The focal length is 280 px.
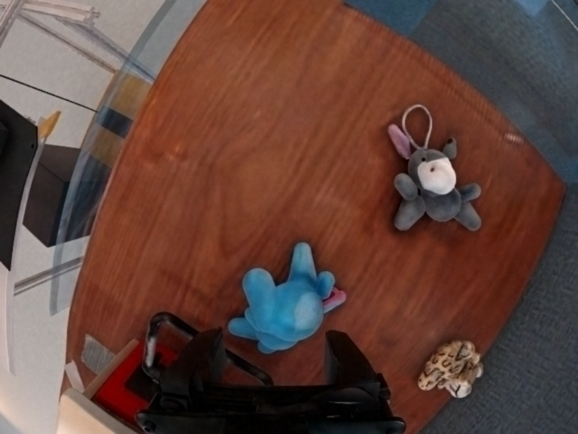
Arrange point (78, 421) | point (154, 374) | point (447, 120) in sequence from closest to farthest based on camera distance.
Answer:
1. point (78, 421)
2. point (154, 374)
3. point (447, 120)

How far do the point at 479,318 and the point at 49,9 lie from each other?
59.4 centimetres

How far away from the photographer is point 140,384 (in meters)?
0.159

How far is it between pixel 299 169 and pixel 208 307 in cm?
12.8

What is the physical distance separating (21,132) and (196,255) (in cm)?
22.9

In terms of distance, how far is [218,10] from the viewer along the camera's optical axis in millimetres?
183

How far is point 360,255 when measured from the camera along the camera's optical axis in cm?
20.6

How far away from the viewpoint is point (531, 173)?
19.8 cm

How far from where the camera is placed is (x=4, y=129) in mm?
168

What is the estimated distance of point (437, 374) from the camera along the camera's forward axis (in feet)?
0.641

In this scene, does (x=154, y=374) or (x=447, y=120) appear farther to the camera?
(x=447, y=120)

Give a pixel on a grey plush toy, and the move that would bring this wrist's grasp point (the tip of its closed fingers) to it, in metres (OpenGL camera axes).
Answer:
(451, 201), offset (0.121, 0.081, -0.032)

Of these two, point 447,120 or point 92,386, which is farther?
point 447,120

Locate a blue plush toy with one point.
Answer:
(277, 330)

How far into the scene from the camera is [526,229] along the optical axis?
8.05 inches

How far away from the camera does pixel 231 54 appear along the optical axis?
18.8 cm

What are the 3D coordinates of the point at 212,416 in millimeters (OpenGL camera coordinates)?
(-26, -67, -77)

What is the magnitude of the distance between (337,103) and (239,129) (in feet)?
0.242

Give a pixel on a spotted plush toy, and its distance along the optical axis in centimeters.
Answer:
[450, 359], 19.0 centimeters

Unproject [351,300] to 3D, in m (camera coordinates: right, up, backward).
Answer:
(0.049, -0.065, -0.210)
